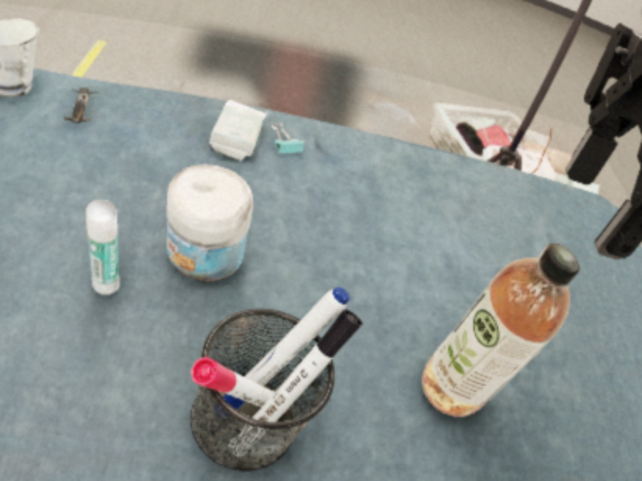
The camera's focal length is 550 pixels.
[request] Depth-wise, the spot at pixel (186, 366) or the black mesh pen cup near (278, 445): which comes first? Reply in plain English.
[reply] Comparing how far the spot at pixel (186, 366) and the black mesh pen cup near (278, 445) are from the camera, the nearer is the black mesh pen cup near (278, 445).
[request] What's the depth of the white marker near (274, 361) in this frame? Roughly is fine. Reply in plain English.
[reply] From where the picture was taken, the white marker near (274, 361) is about 38 centimeters away.
[request] Compute the depth of the jar near (211, 267) in camera coordinates. Roughly is fine. Reply in plain English.
[reply] The distance from the camera to the jar near (211, 267) is 49 centimeters.
[request] how far between the white cup near (14, 61) and the white marker near (274, 361)
Roughly is fine. Reply in plain English.
[reply] Straight-line distance, the white cup near (14, 61) to the white marker near (274, 361): 49 centimeters.
[request] how far away is the white cup near (14, 61) from the camera in this shot
Roughly is fine. Reply in plain English.
[reply] The distance between the lens and the white cup near (14, 61) is 57 centimeters.
[request] What's the distance to the spot at pixel (219, 125) from the camera position? Roughly is fine. Reply in plain English.
[reply] The camera is separated from the spot at pixel (219, 125) by 63 centimeters.
[request] The amber drink bottle near (513, 333) and the spot at pixel (366, 108): how much farther off is the second one? Roughly is fine. Reply in plain English.
[reply] The depth of the spot at pixel (366, 108) minus the depth of the amber drink bottle near (513, 333) comes out to 186 centimeters.
[request] How much farther from the viewer is the spot at pixel (500, 220) than the spot at pixel (141, 303)? Roughly is fine. Reply in plain English.
[reply] Subtracting the depth of the spot at pixel (141, 303) from that of the spot at pixel (500, 220) gives 23 centimeters.
